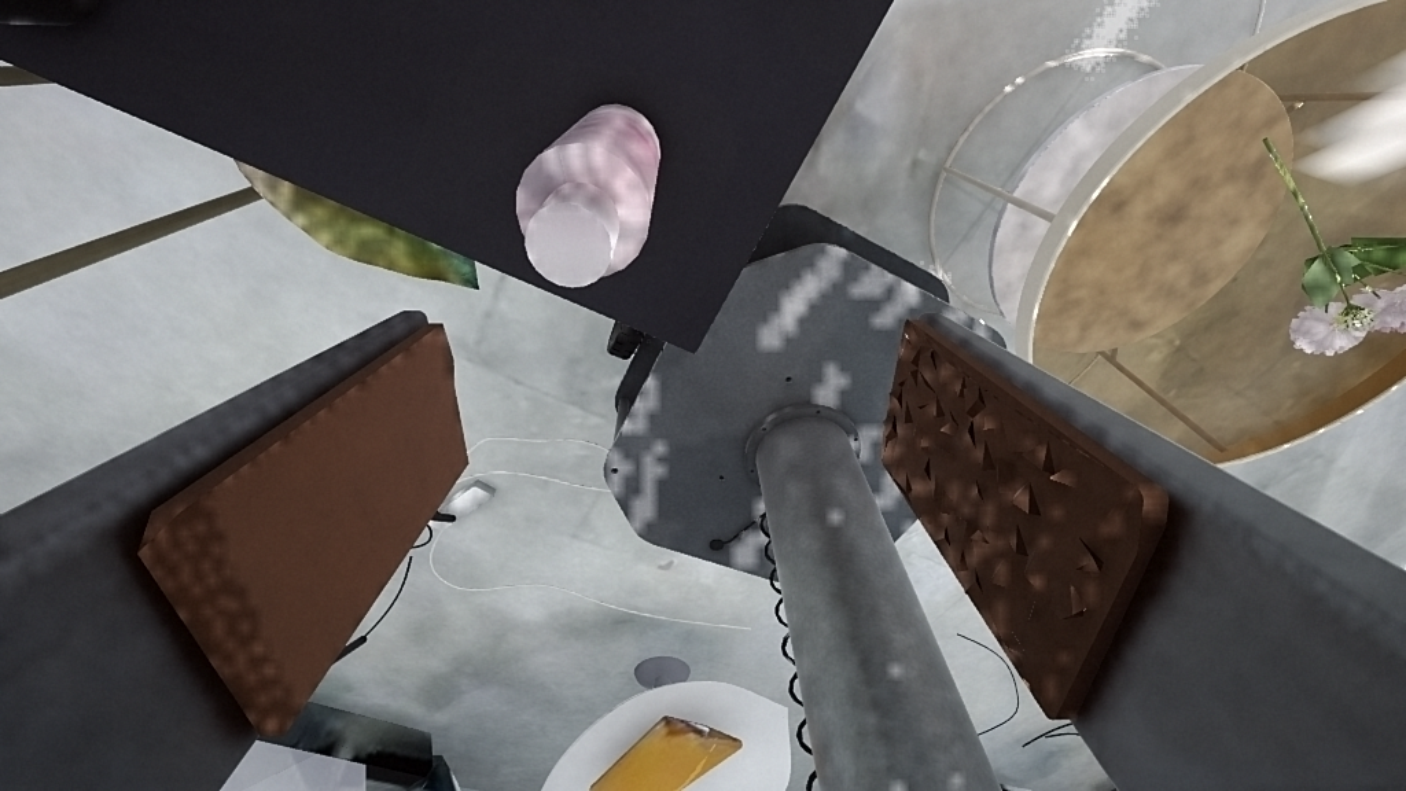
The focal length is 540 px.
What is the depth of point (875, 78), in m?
0.938
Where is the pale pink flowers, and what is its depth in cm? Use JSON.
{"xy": [1316, 339], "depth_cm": 65.6}
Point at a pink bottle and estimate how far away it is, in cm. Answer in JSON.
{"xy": [611, 158], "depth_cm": 15.5}
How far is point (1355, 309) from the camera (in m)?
0.613
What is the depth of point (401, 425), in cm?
6.8
